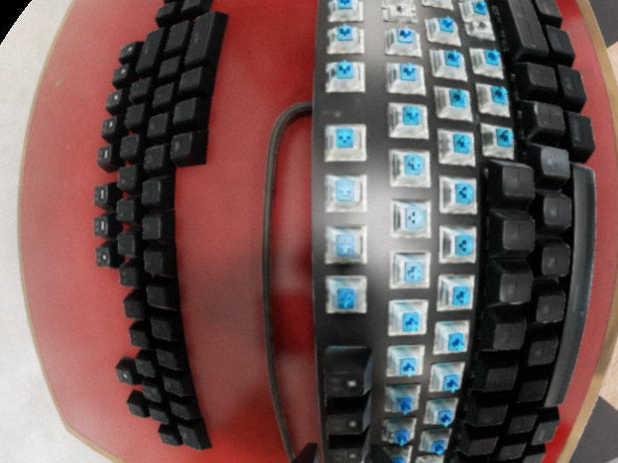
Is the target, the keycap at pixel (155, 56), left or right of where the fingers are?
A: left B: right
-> A
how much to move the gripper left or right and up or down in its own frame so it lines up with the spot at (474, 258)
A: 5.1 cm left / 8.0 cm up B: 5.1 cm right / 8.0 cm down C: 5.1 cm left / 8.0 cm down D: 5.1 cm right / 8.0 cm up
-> D
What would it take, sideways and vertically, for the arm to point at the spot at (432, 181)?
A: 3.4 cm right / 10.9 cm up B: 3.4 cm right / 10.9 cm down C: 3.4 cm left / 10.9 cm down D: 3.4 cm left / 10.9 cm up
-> A
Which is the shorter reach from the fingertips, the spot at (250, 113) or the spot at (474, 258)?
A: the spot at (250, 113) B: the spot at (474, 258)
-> B
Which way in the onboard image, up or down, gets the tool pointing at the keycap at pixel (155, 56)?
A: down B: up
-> B
